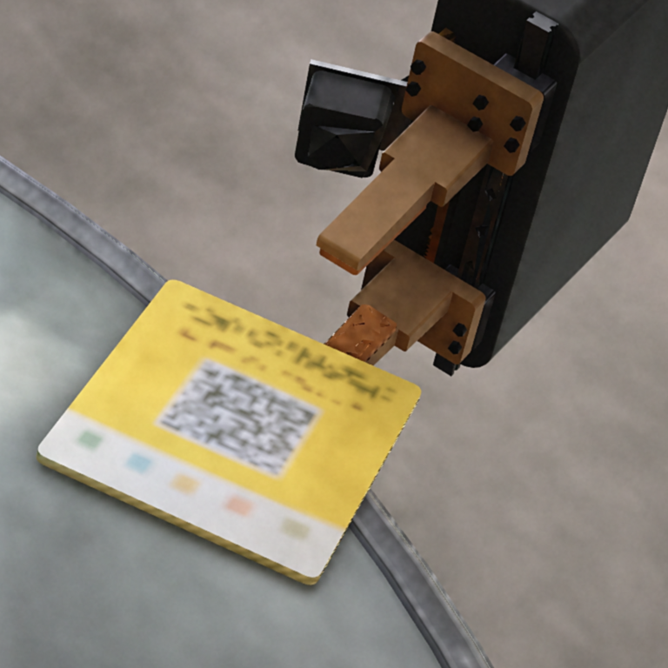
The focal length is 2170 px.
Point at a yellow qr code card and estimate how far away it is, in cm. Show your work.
Pixel: (277, 399)
Edge pixels: (100, 366), (369, 488)
Size in pixels = √((369 - 100)² + (488 - 366)²) = 295 px
Real size ≈ 7.8 cm
Depth = focal length × real size / size in pixels = 2170 × 7.8 / 295 = 57.4 cm
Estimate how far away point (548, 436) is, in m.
1.731
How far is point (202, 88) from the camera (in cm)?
197.7
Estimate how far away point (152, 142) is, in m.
1.896
